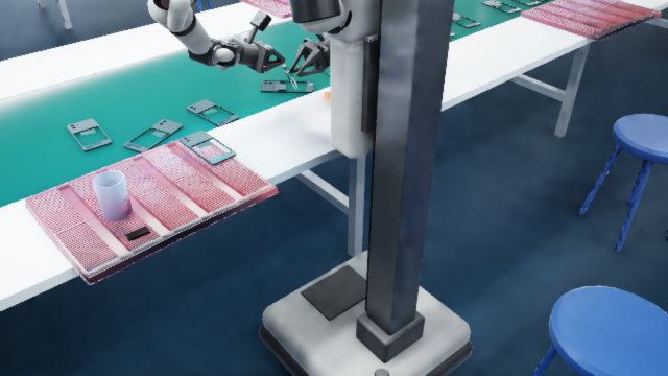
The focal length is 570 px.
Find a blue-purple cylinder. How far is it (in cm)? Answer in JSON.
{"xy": [115, 195], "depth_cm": 117.8}
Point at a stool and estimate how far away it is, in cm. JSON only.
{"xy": [645, 128], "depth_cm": 214.7}
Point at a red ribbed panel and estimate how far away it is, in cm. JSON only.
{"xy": [222, 189], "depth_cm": 132.4}
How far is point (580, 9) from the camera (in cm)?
230.0
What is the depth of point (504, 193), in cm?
258.2
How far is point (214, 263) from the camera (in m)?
2.213
